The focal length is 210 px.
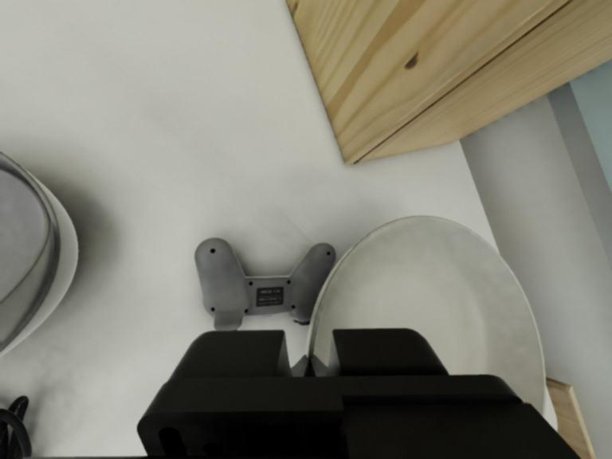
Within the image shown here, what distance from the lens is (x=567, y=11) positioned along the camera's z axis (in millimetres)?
137

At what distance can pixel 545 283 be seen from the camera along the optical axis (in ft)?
1.490

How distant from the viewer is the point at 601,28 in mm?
177

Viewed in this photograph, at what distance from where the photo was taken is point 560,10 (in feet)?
0.439

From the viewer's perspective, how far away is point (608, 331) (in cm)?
39.7

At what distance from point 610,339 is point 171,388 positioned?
0.731 meters

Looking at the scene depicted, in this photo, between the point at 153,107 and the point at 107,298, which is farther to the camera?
the point at 153,107

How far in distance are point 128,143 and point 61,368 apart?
212 millimetres

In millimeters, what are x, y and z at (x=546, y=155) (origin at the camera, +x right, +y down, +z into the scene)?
(466, -143, 401)

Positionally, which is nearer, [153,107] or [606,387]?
[153,107]

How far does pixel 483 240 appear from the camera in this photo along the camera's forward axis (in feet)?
0.619

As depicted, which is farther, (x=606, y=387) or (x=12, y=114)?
(x=606, y=387)

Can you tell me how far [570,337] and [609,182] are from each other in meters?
0.337

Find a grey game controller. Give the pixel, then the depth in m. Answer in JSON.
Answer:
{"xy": [272, 293], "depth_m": 0.223}

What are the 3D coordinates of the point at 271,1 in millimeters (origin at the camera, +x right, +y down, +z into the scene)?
(-54, -353, 320)

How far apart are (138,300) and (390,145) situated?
35.7 centimetres

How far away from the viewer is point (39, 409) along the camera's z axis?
164mm

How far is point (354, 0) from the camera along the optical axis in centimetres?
23.0
